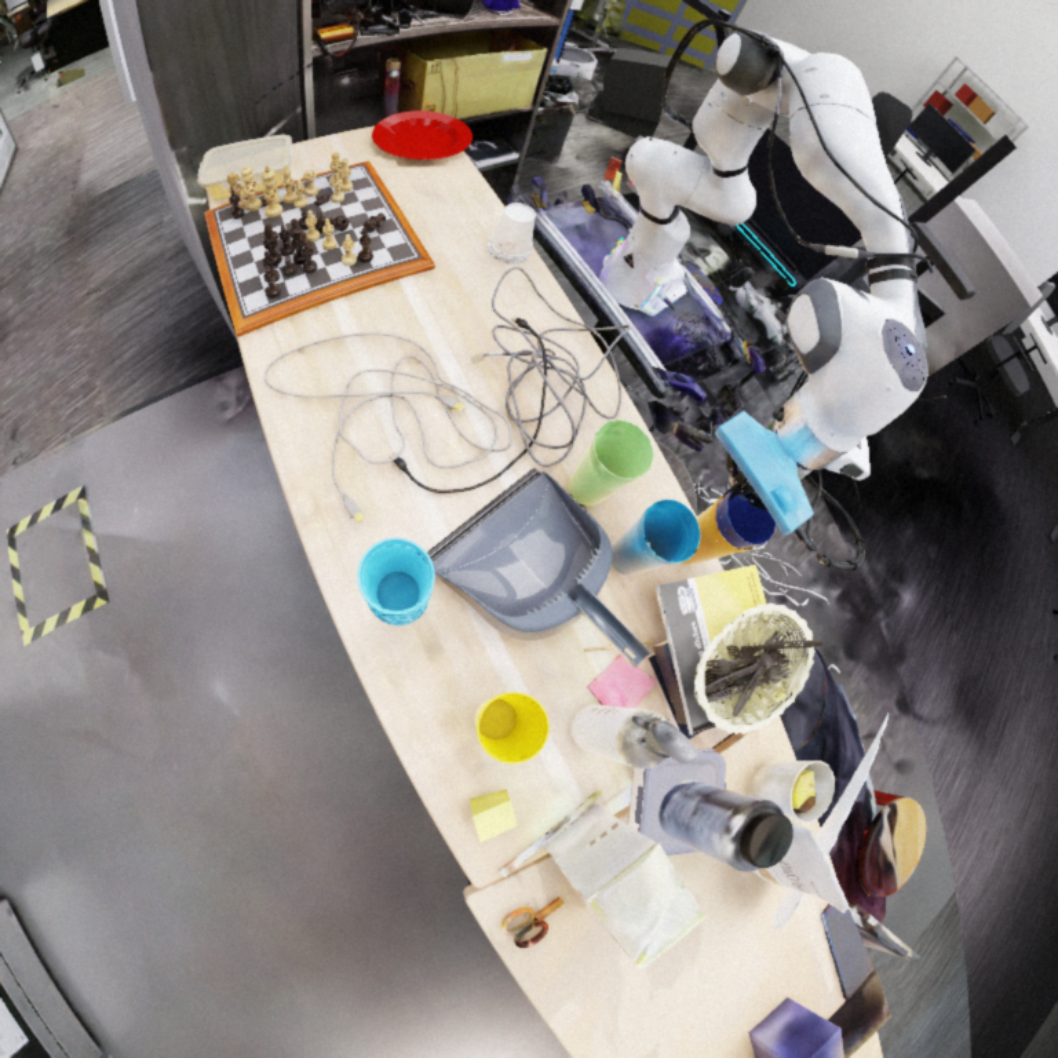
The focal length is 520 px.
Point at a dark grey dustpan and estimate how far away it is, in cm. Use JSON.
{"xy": [544, 584], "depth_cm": 76.0}
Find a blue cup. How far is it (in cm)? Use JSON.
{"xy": [400, 587], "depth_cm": 59.5}
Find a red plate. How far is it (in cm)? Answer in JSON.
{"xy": [393, 139], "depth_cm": 96.6}
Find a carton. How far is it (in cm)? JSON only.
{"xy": [645, 927], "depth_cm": 45.7}
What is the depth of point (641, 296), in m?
1.042
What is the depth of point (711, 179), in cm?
72.5
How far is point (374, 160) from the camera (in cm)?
93.8
